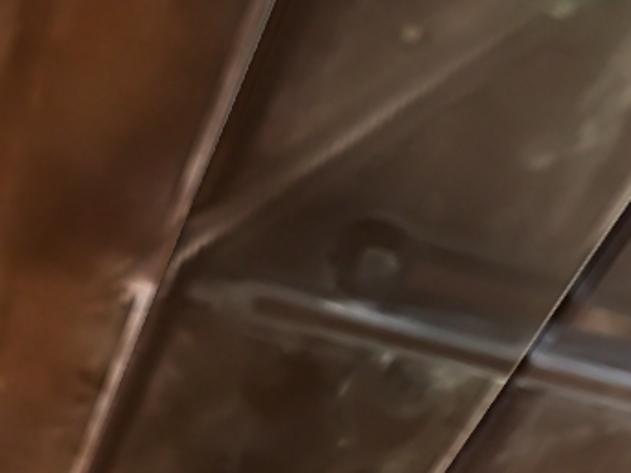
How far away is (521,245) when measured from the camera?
218 millimetres

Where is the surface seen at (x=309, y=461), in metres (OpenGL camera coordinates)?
(-0.001, -0.052, -0.249)

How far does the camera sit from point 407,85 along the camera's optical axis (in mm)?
200

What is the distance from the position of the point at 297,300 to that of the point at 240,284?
1.2 cm

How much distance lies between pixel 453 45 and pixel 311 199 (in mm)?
40

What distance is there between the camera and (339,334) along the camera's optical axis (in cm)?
22.9

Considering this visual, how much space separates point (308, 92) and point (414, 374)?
0.229ft

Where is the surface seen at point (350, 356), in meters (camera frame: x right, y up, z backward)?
(0.007, -0.026, -0.232)

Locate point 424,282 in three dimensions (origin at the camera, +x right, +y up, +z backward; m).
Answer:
(0.022, -0.009, -0.222)

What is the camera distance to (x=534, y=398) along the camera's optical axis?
239 millimetres

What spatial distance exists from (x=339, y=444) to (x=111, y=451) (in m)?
0.053

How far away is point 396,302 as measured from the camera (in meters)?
0.225

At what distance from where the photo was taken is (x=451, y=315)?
0.227 m

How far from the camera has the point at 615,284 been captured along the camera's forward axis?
22.3 cm

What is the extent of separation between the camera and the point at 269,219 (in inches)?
8.43

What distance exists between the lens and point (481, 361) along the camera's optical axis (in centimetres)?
23.3

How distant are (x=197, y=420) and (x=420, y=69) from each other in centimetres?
9.5
